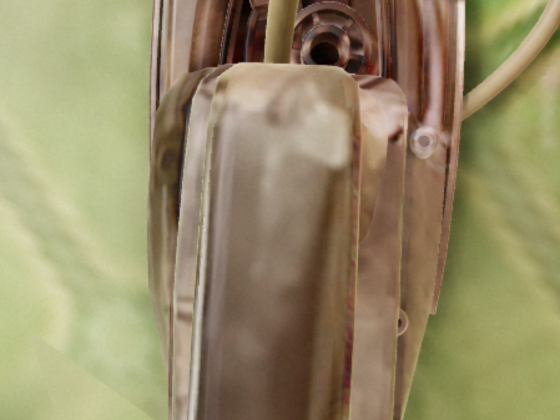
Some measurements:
Please report the distance between the lens and the point at (197, 310). Report lengths in millimetres. Answer: 120 mm
What is the distance between the camera and the point at (344, 192)? Report lengths in millimetres. Answer: 120 mm
How far away from the viewer does the point at (407, 80) sit? Report lengths in millimetres. Answer: 215 mm
Let me know whether the point at (156, 256) is farther from the camera than 500 mm. Answer yes or no. Answer: no
